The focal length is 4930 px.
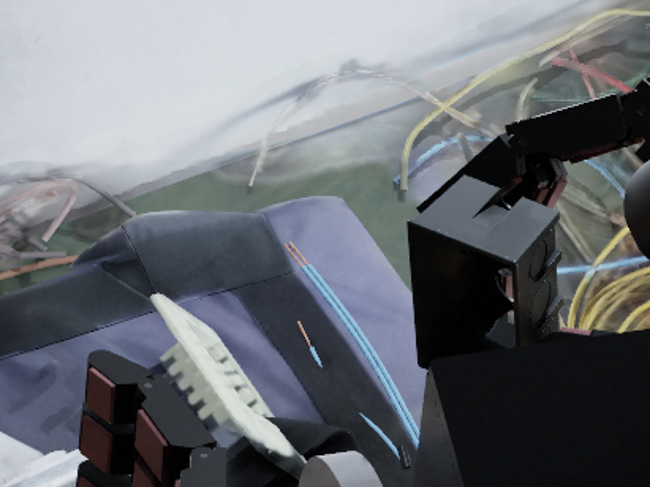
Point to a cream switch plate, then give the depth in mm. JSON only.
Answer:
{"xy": [214, 383], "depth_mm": 2588}

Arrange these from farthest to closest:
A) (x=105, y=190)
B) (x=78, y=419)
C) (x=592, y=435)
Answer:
(x=105, y=190)
(x=78, y=419)
(x=592, y=435)

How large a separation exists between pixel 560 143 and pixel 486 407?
0.638 metres

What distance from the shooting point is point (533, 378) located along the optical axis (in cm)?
183.2

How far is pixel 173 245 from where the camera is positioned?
270.3 cm

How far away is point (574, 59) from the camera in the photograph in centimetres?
325.7

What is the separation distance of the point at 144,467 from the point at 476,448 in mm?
617

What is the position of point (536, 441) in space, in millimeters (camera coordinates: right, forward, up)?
(78, 1814, -73)

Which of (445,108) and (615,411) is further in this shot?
(445,108)

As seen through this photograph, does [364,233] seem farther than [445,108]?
No

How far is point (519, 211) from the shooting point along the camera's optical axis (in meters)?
2.403

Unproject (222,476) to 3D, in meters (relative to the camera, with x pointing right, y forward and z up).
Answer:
(-0.049, 2.351, -0.111)

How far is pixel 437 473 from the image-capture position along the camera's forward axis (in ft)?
6.059

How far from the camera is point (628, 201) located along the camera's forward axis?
171.2 centimetres

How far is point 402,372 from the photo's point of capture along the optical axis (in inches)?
105.40

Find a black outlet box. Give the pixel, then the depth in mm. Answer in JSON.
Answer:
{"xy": [459, 309], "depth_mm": 2468}

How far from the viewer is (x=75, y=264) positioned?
8.996 feet
